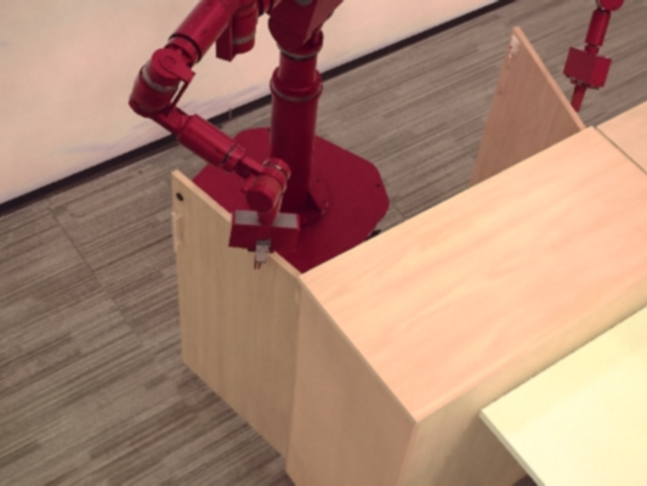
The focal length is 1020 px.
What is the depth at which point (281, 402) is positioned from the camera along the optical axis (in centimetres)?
261.7

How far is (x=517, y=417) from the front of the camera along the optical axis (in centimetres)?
216.3

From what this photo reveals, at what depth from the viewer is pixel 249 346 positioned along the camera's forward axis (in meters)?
2.569

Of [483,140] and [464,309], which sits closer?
[464,309]

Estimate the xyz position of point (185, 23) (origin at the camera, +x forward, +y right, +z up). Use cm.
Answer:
(196.8, -26.7, 42.2)

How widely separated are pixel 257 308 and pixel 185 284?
1.058ft

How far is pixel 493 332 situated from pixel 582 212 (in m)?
0.424

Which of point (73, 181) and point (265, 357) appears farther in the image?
point (73, 181)

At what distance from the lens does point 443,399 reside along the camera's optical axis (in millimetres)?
2004

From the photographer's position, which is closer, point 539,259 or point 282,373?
point 539,259

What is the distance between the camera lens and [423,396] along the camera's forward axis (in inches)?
78.92

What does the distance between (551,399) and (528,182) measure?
0.517 meters

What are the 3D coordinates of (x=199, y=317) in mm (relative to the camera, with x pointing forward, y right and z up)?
(2703, -328, -198)

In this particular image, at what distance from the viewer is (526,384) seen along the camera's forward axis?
2216 mm

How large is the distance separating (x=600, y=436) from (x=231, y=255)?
2.991ft

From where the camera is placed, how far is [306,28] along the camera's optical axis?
2422 mm

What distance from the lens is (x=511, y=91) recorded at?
9.411ft
